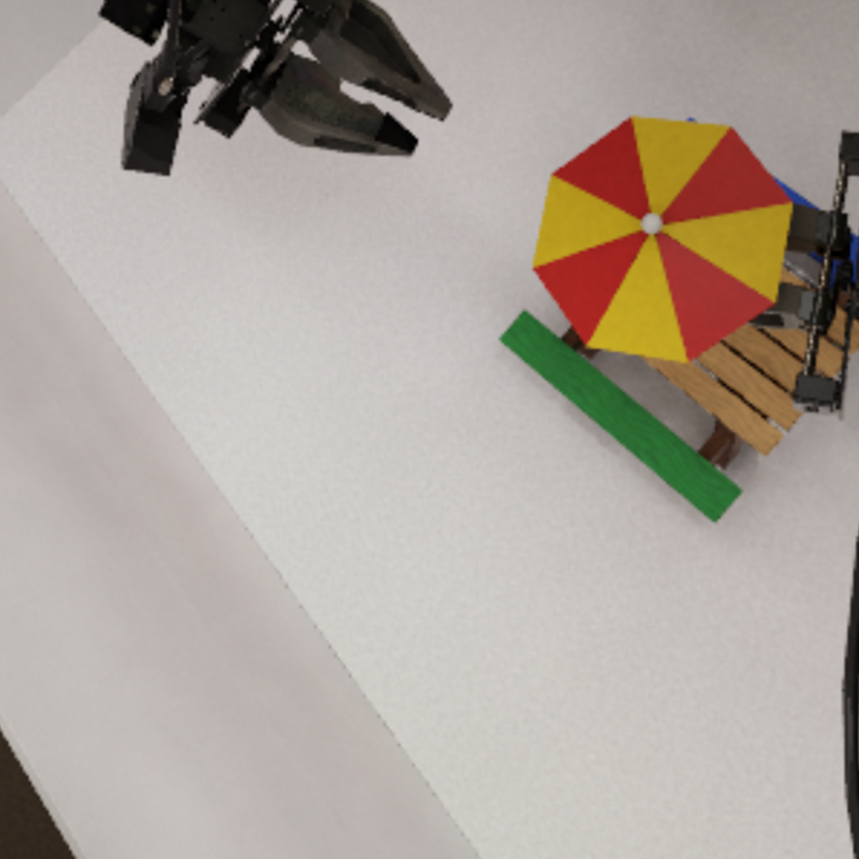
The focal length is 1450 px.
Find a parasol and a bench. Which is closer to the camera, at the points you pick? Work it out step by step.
Parasol: at (632, 240), depth ≈ 76.1 cm
Bench: at (552, 350), depth ≈ 98.8 cm
Depths: 76.1 < 98.8
Closer to the camera: parasol
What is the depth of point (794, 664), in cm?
94.7
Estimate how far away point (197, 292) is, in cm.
115.8
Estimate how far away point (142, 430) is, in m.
1.064
